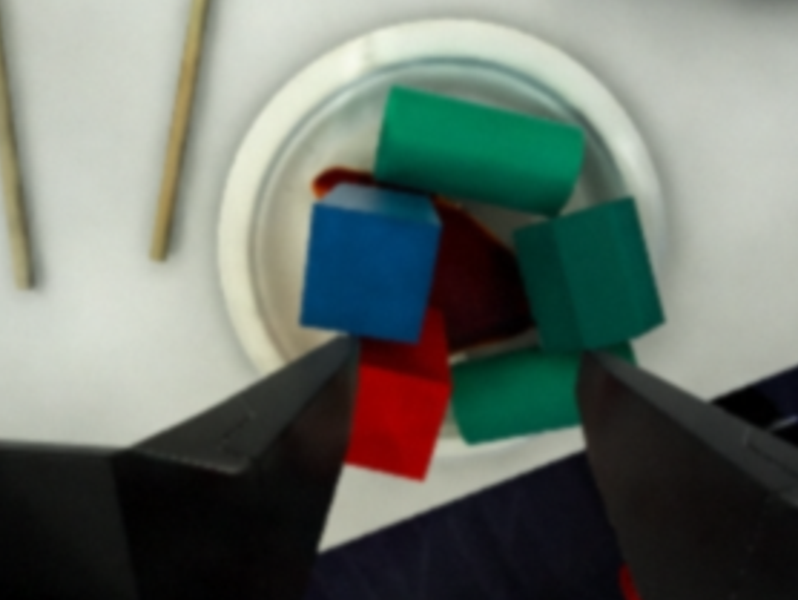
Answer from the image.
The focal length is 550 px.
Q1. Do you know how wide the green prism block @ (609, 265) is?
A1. About 0.038 m.

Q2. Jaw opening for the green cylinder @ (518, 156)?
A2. About 0.028 m.

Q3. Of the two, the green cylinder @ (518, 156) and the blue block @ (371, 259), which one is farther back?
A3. The green cylinder.

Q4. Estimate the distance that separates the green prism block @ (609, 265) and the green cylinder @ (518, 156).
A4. About 0.041 m.

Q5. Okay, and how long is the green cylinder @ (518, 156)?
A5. About 0.059 m.

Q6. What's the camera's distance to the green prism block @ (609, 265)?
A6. About 0.157 m.

